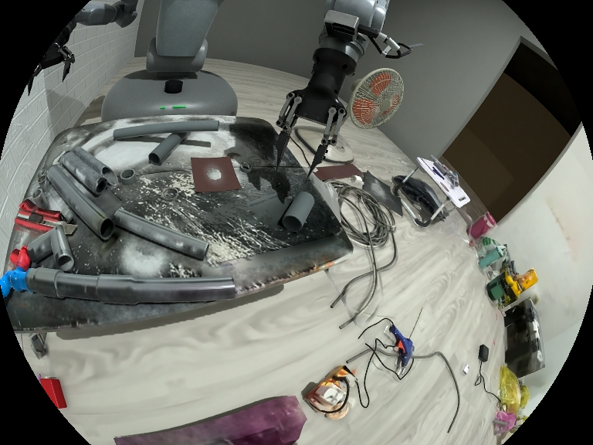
Q: Which is the more distant of the spot at [150, 297] and the dark grey sheet located at [384, 195]?
A: The dark grey sheet located at [384, 195]
Q: Not the pixel distance, the real one: how far is the short grey pipe located at [294, 212] from the grey elbow fitting located at [62, 248]?
A: 332 millimeters
Q: Camera-to-short grey pipe located at [294, 212] range?
A: 311 millimeters
Q: Camera distance of the spot at [220, 103]?
A: 576 millimeters
Q: Is it the brown sandpaper located at [199, 181] or the spot at [476, 233] that's closer to the camera?
A: The brown sandpaper located at [199, 181]
Q: Okay, how far behind the grey elbow fitting located at [62, 248] does the spot at [303, 109] sit?
A: 138 millimeters
Q: what is distance of the spot at [346, 22] to the camera
A: 165 millimeters
